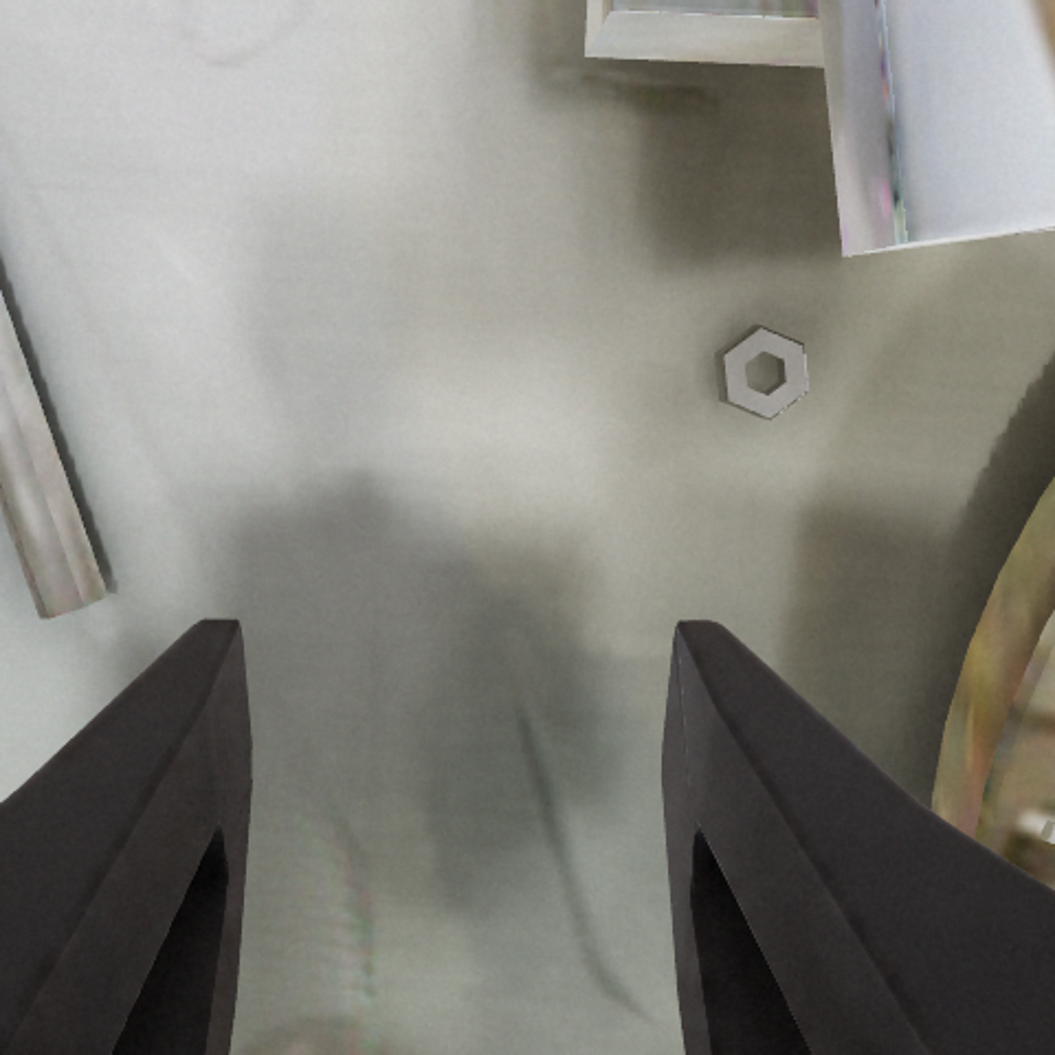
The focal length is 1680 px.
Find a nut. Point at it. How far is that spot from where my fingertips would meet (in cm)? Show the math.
Where the fingertips would meet: at (456, 688), depth ≈ 11.9 cm
Nut: at (730, 363), depth ≈ 17.7 cm
Ahead = object depth − fingertip depth = 17.7 − 11.9 = 5.8 cm
Right of the fingertips ≈ 3.1 cm
Down from the fingertips ≈ -2.9 cm
Total distance = √(ahead² + right² + down²) = √(5.8² + 3.1² + (-2.9)²) = 7.2 cm
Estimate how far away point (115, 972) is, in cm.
7.8
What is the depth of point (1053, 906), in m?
0.072
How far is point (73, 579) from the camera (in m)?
0.179
